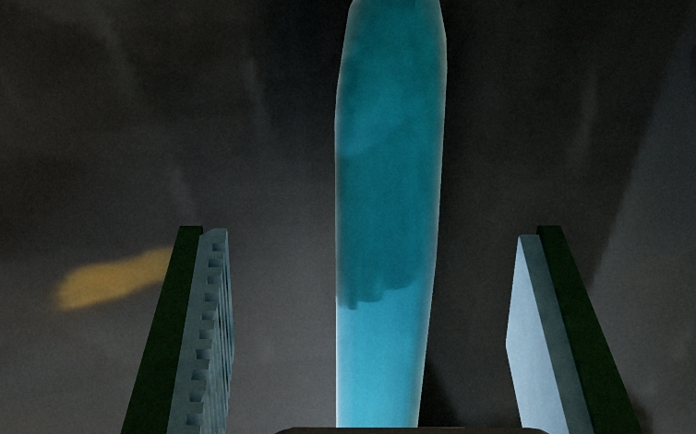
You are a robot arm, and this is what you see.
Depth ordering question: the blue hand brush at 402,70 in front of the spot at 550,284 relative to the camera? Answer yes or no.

yes

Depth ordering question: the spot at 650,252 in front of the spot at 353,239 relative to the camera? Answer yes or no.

no

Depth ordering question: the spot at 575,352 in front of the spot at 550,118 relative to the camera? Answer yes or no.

yes

